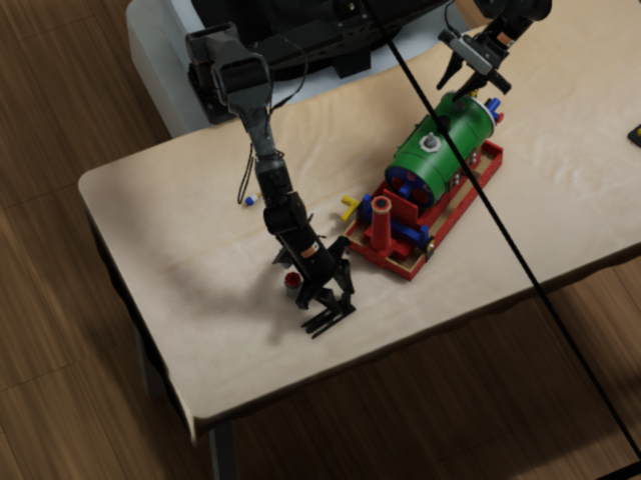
The spot at pixel (142, 70) vs the chimney @ (382, 242), which is nearer the lens?
a) the spot at pixel (142, 70) b) the chimney @ (382, 242)
Answer:
b
Is it the case that the spot at pixel (445, 81) is closer to the camera than the spot at pixel (23, 18)?
a) Yes b) No
Answer:
a
How far does the blue bar @ (412, 234) lie from the point of view of this shot?
a) 12.68 m b) 4.17 m c) 2.39 m d) 7.27 m
Answer:
b
Estimate the camera's range to the spot at pixel (324, 131).
a) 4.37 m b) 13.66 m c) 7.73 m d) 24.14 m
Answer:
a
